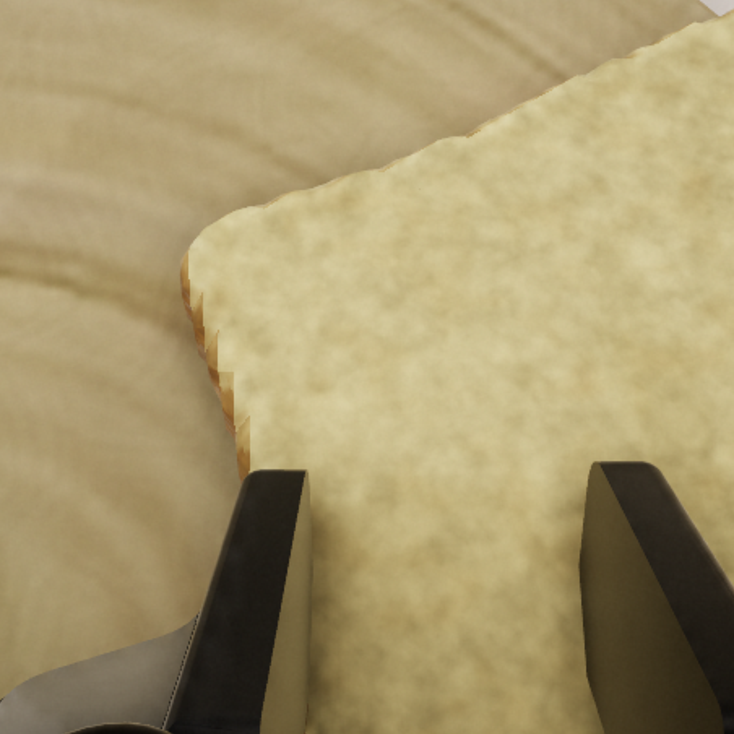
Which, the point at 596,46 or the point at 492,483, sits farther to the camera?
the point at 596,46

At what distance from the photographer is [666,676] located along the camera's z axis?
0.203ft

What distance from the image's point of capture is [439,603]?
0.090 m

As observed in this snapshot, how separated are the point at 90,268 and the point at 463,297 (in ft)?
0.193

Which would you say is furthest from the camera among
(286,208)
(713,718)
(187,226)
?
(187,226)

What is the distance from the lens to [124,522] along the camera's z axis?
0.379ft

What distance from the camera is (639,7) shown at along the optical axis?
14.7 centimetres

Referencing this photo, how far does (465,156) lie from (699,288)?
0.033 meters

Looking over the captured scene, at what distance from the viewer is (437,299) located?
105 millimetres

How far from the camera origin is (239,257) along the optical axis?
10.8 cm

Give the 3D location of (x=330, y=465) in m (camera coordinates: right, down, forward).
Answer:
(-0.004, 0.011, 0.097)

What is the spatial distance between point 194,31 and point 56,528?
0.082 metres

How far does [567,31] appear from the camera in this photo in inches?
5.75

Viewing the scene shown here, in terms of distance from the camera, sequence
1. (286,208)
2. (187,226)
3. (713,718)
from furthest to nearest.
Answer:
(187,226), (286,208), (713,718)

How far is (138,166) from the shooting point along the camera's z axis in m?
0.137

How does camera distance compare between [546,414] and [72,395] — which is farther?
[72,395]

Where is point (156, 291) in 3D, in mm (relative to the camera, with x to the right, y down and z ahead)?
(-31, -11, 131)

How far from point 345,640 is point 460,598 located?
1.3 centimetres

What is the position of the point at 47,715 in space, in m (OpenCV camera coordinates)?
(-0.021, 0.023, 0.057)

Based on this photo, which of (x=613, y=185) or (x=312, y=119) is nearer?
(x=613, y=185)

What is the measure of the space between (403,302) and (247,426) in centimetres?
2.3

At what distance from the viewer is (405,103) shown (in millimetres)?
143
